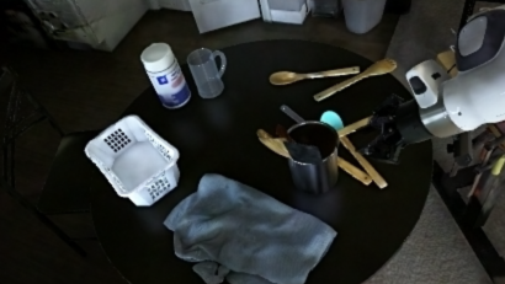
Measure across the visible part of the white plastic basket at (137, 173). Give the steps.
Physical size: about 19.9 cm
Edges: (109, 182), (163, 139)
Size in the image = sqrt((163 - 109)^2 + (182 - 139)^2) = 69 px
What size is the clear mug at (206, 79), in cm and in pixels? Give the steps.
Physical size: about 16.7 cm
Edges: (206, 49), (206, 98)
Size in the image = 98 - 49 = 49 px
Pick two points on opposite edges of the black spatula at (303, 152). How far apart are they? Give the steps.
Physical size: about 8.0 cm
Edges: (287, 150), (321, 156)
Size in the image = sqrt((321 - 287)^2 + (156 - 150)^2) = 35 px
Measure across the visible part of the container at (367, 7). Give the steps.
Physical size: about 25.4 cm
Edges: (343, 7), (383, 7)
Size in the image = 383 - 343 = 40 px
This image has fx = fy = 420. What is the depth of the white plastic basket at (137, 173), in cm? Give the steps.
Depth = focal length * physical size / size in the image = 420 * 19.9 / 69 = 121.1 cm
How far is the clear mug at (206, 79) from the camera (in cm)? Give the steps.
Depth = focal length * physical size / size in the image = 420 * 16.7 / 49 = 143.1 cm
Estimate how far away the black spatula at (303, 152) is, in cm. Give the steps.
Depth = focal length * physical size / size in the image = 420 * 8.0 / 35 = 96.0 cm
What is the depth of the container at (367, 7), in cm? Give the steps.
Depth = focal length * physical size / size in the image = 420 * 25.4 / 40 = 266.7 cm
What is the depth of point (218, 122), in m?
1.40
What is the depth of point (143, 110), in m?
1.52
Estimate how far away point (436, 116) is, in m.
0.66
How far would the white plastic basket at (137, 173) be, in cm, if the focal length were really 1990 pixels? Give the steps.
Depth = focal length * physical size / size in the image = 1990 * 19.9 / 69 = 573.9 cm
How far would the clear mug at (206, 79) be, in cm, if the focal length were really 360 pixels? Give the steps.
Depth = focal length * physical size / size in the image = 360 * 16.7 / 49 = 122.7 cm
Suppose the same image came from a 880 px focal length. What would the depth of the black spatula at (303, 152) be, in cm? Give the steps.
Depth = focal length * physical size / size in the image = 880 * 8.0 / 35 = 201.1 cm
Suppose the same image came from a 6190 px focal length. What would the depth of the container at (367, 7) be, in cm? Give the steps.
Depth = focal length * physical size / size in the image = 6190 * 25.4 / 40 = 3930.7 cm
